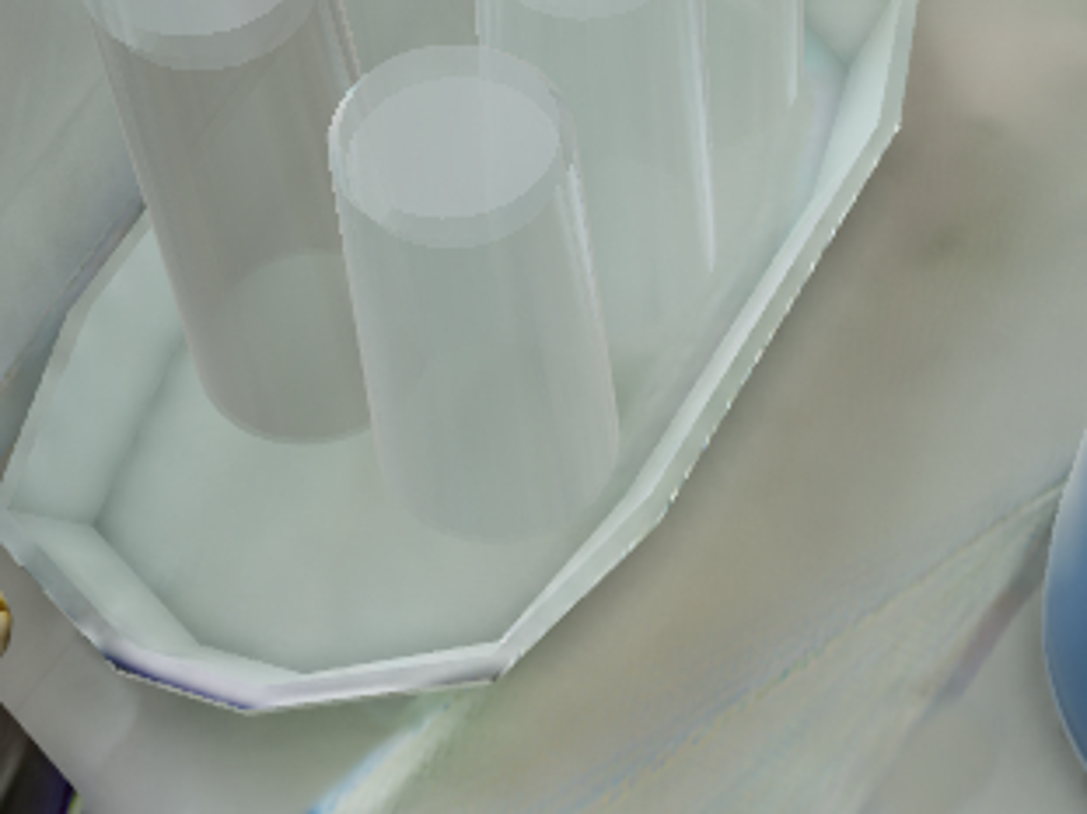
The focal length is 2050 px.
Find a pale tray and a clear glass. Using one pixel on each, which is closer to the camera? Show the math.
Pale tray: pixel (186, 595), depth ≈ 52.3 cm
Clear glass: pixel (445, 298), depth ≈ 43.8 cm
Depths: 43.8 < 52.3
Closer: clear glass
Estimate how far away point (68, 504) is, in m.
0.524
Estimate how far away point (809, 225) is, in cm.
54.9
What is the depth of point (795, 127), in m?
0.590
